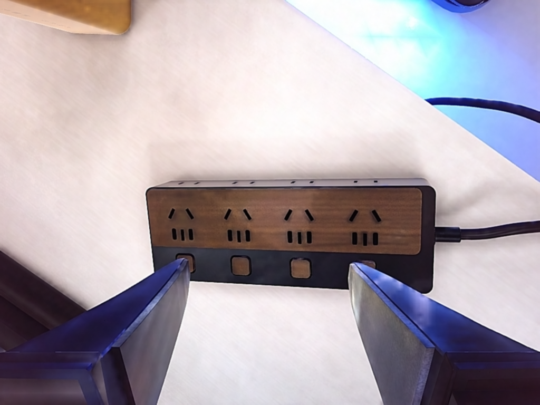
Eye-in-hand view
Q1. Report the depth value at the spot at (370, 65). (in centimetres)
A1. around 26.6 cm

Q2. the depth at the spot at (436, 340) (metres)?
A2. around 0.101 m

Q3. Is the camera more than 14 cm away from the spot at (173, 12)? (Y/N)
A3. Y

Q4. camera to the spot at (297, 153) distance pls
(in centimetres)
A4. around 28.9 cm

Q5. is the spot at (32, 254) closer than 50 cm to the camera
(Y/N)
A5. Y

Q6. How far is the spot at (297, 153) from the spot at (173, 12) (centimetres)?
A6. around 13.3 cm

